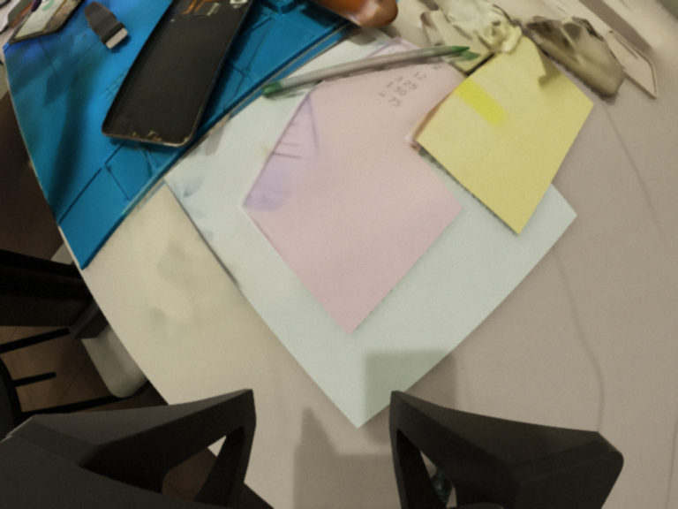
- From the tips of the fingers, how far is it to the crumpled white tissue at (x=458, y=14)?
A) 253 mm B) 159 mm
- A)
- Estimate the distance between the camera and the white paper sheet at (x=396, y=356).
A) 162 mm B) 420 mm C) 261 mm D) 676 mm
- A)
- How far is the black phone back cover at (x=168, y=79) displaced sideways from the gripper fingers?
A) right 113 mm B) left 113 mm
- B)
- How far forward along the gripper's pointing direction does the yellow paper note at (x=488, y=117) sit relative to the gripper's fingertips?
A) 176 mm B) 89 mm
- B)
- Lateral shift needed to align the end effector with the pink paper note at (x=338, y=238)?
- right 6 mm
- In the direction the gripper is pointing, how far off is the pink paper note at (x=338, y=238)?
A) 289 mm B) 37 mm C) 73 mm D) 146 mm
- C)
